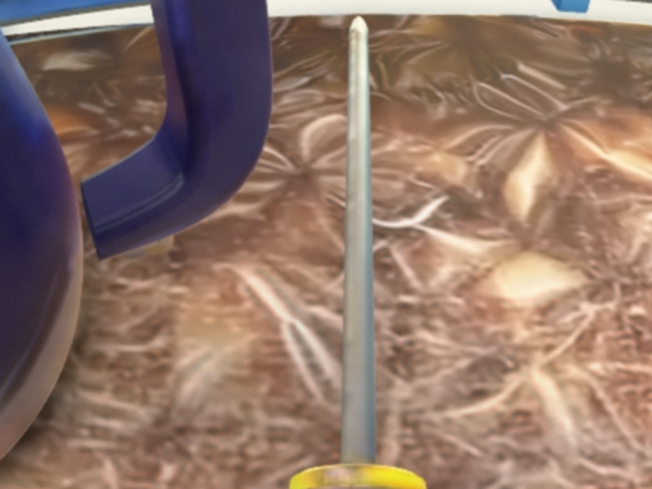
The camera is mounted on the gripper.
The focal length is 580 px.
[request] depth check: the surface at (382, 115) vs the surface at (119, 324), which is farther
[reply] the surface at (382, 115)
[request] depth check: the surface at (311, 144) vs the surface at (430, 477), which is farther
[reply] the surface at (311, 144)
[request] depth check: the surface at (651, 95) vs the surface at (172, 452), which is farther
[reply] the surface at (651, 95)
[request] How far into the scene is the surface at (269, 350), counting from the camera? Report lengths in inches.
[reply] roughly 5.9 inches
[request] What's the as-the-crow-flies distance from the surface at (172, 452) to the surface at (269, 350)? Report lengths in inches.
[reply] roughly 1.4 inches
